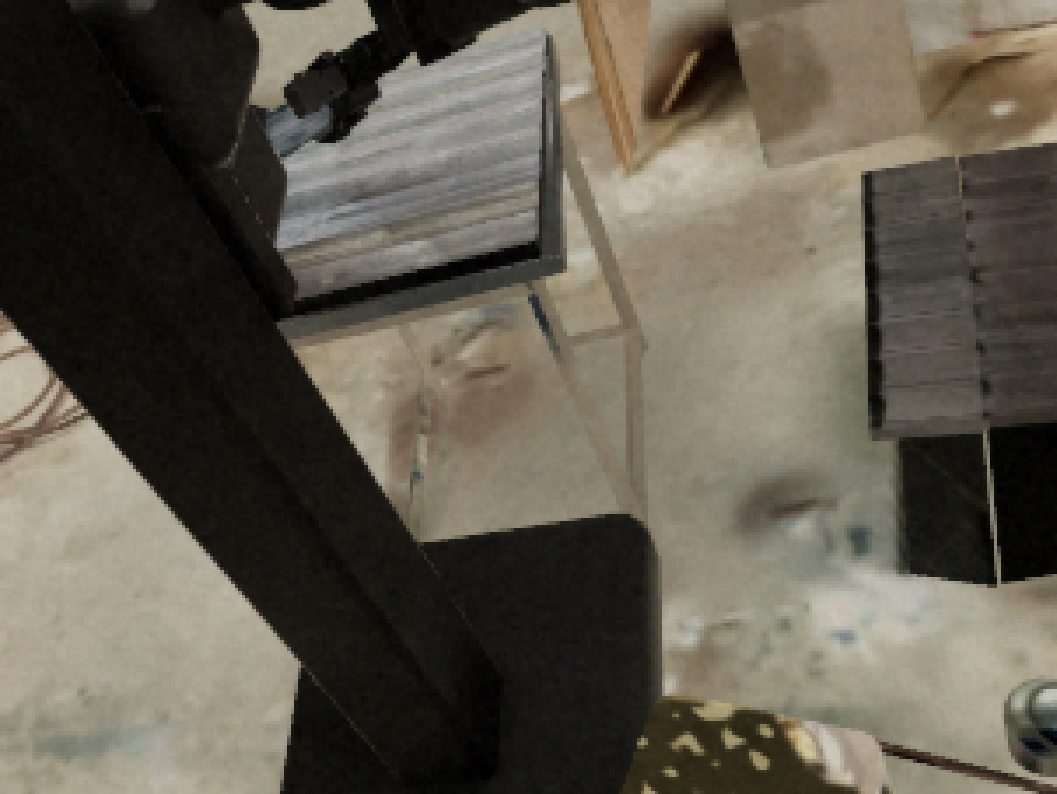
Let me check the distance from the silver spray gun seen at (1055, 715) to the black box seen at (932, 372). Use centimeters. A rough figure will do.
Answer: Roughly 47 cm
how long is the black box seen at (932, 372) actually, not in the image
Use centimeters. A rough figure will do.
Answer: Roughly 61 cm
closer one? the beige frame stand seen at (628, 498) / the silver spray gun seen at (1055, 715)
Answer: The silver spray gun
